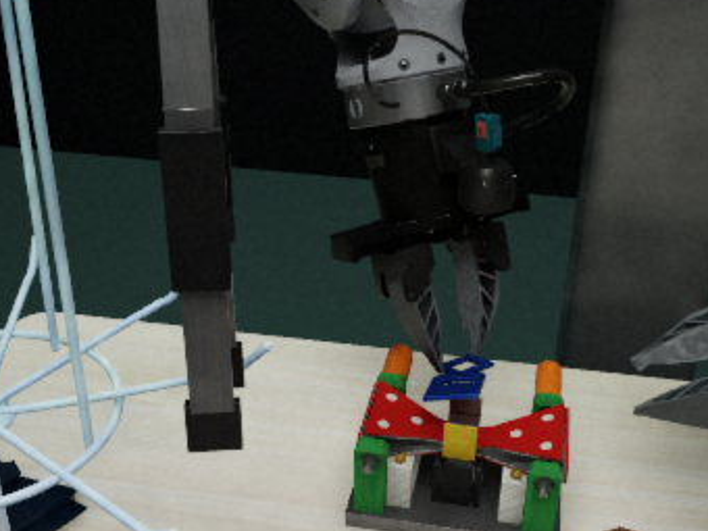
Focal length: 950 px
The jig at <486, 511> lies at roughly 22.8 inches from the camera.
The distance from the camera to the surface at <423, 284> is 22.7 inches.
The image puts the blue slotted plate at <473, 384> at a depth of 22.5 inches.
From the camera's viewpoint, the farther of the surface at <590, 348> and the yellow strip at <461, 446> is the surface at <590, 348>.
